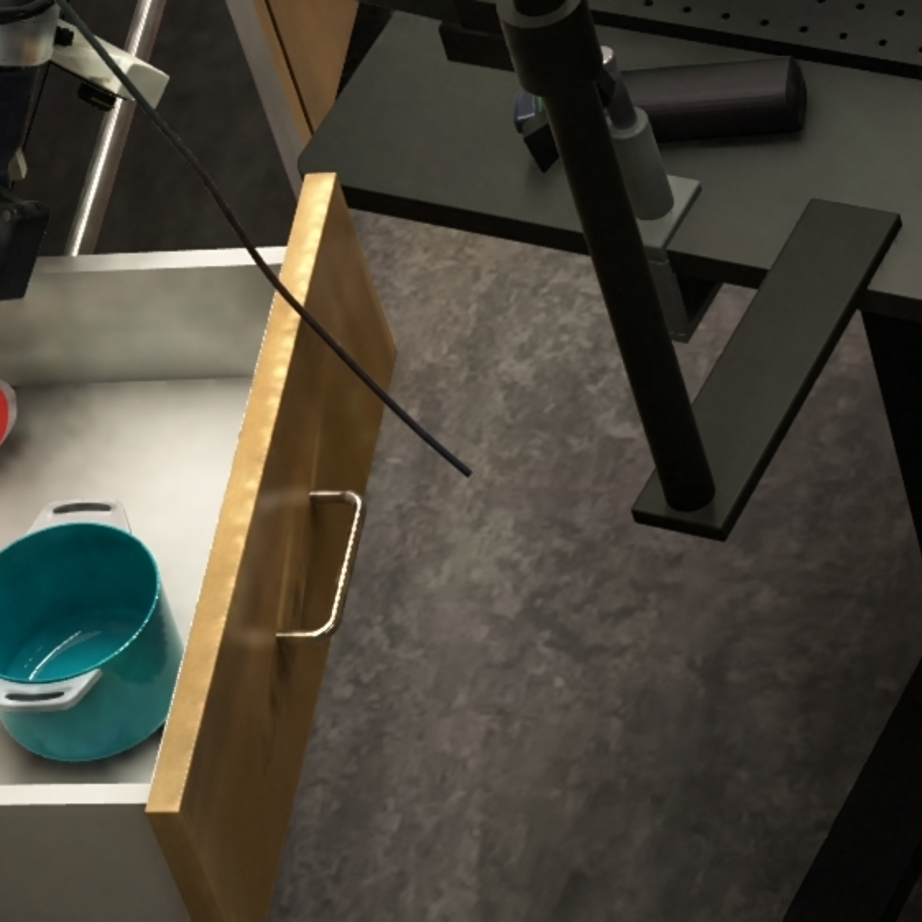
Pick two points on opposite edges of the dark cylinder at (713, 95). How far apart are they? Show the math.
Physical span ≈ 4.4 cm
Opposite edges: (711, 62), (717, 139)
Span in the image = √((717 - 711)² + (139 - 62)²) = 77 px
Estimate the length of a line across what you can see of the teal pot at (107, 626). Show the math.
Physical span ≈ 13.3 cm
Opposite edges: (25, 535), (131, 747)
Span in the image = √((131 - 25)² + (747 - 535)²) = 237 px
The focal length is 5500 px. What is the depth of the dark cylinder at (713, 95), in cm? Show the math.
Depth = focal length × physical span / span in the image = 5500 × 4.4 / 77 = 314.3 cm
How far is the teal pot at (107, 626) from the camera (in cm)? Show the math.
Depth = focal length × physical span / span in the image = 5500 × 13.3 / 237 = 308.6 cm
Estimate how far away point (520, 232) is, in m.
3.175
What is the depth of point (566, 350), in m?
4.152
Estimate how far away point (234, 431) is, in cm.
315.0
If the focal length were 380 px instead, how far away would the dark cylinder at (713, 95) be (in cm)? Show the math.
Depth = focal length × physical span / span in the image = 380 × 4.4 / 77 = 21.7 cm
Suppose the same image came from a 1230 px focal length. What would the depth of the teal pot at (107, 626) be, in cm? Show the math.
Depth = focal length × physical span / span in the image = 1230 × 13.3 / 237 = 69.0 cm
